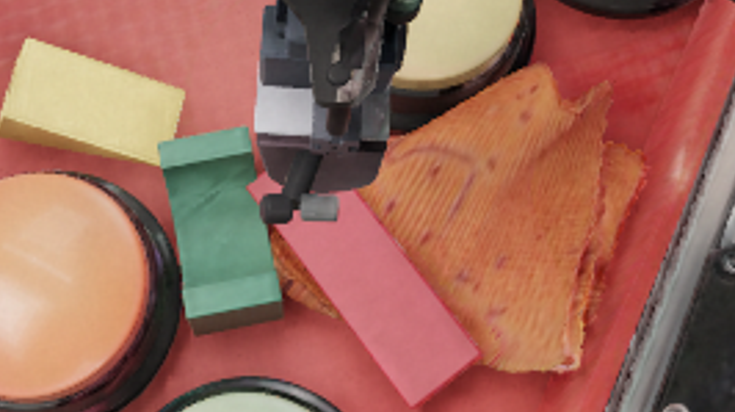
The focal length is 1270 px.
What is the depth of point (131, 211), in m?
0.41
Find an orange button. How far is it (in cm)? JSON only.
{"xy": [37, 333], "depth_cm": 38.0}
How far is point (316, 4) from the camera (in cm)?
24.2
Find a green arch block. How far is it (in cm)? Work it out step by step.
Location: (211, 266)
Endpoints: (201, 135), (238, 328)
Apparent size = sqrt((238 - 201)^2 + (328 - 135)^2) = 197 px
Actual size ≈ 6.4 cm
Distance = focal length * actual size / apparent size = 1270 * 6.4 / 197 = 41.3 cm
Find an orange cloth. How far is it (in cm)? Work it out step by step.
Location: (487, 170)
Endpoints: (463, 102), (599, 301)
Apparent size = sqrt((599 - 463)^2 + (301 - 102)^2) = 241 px
Actual size ≈ 7.8 cm
Distance = focal length * actual size / apparent size = 1270 * 7.8 / 241 = 41.1 cm
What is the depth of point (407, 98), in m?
0.42
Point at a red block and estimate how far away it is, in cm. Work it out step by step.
Location: (396, 344)
Endpoints: (343, 319), (414, 265)
Apparent size = sqrt((414 - 343)^2 + (319 - 265)^2) = 89 px
Actual size ≈ 2.9 cm
Distance = focal length * actual size / apparent size = 1270 * 2.9 / 89 = 41.4 cm
